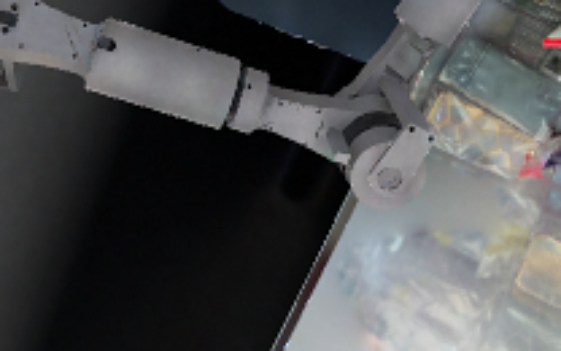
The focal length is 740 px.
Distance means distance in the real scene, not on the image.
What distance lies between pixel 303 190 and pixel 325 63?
31.7cm

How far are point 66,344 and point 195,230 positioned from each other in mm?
504

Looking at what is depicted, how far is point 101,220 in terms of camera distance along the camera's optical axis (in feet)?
6.649

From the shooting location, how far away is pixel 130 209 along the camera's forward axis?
1.994 metres

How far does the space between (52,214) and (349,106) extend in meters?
1.631

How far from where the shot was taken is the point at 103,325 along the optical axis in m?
2.030

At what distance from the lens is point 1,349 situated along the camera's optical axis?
214.7cm

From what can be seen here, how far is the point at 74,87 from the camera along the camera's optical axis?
204.8 centimetres

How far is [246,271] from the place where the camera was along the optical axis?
1.885 m

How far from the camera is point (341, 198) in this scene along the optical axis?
1.796 m

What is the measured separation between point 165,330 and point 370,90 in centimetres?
144.9

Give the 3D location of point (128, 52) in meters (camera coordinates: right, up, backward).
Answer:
(-0.117, 0.094, -0.556)

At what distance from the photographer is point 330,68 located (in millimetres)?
1794

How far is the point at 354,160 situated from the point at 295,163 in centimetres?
126.0

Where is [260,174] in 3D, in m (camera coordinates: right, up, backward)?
(-0.051, 0.006, -1.865)

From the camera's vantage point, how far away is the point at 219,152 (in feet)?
6.238

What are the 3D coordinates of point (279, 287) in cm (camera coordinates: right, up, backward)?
(-0.4, -27.2, -185.7)
